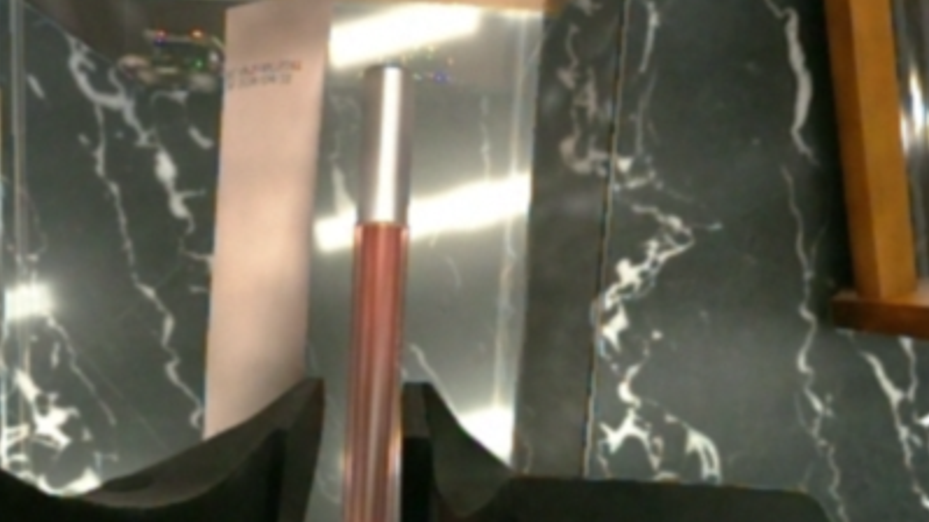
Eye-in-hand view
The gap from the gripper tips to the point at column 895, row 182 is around 8.6 in.
